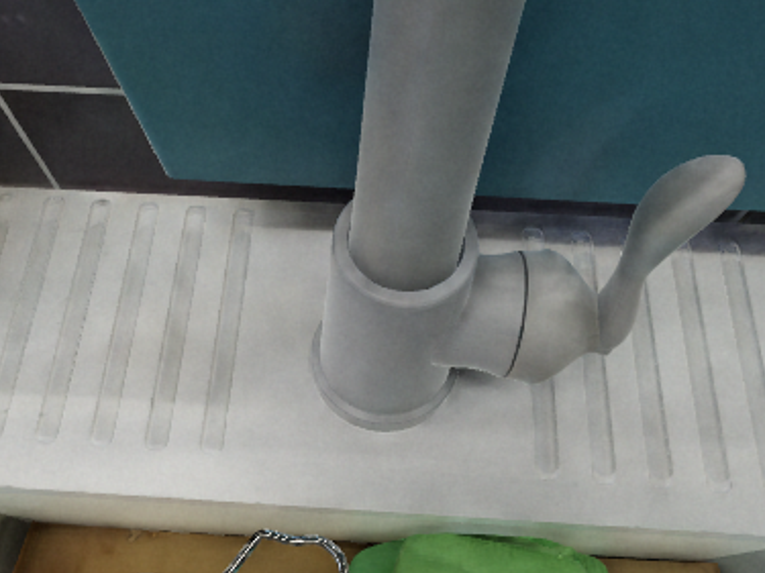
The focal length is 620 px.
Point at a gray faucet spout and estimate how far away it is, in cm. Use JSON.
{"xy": [437, 105], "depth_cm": 9.2}
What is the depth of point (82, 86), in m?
0.193
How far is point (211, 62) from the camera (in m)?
0.139
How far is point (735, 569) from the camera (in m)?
0.268
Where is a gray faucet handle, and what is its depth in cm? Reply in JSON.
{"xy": [574, 329], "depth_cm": 15.7}
